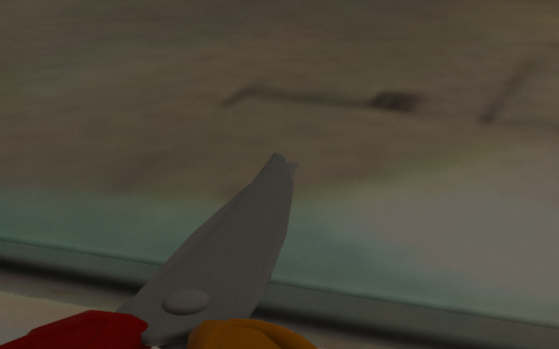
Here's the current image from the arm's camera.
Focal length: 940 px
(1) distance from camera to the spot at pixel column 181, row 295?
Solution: Approximately 18.0 centimetres
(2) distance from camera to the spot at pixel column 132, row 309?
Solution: Approximately 17.9 centimetres
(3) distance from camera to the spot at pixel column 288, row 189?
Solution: Approximately 23.0 centimetres
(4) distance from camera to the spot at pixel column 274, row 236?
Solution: Approximately 20.6 centimetres
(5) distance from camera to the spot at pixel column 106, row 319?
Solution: Approximately 16.9 centimetres
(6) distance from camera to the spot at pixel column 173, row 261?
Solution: Approximately 20.2 centimetres
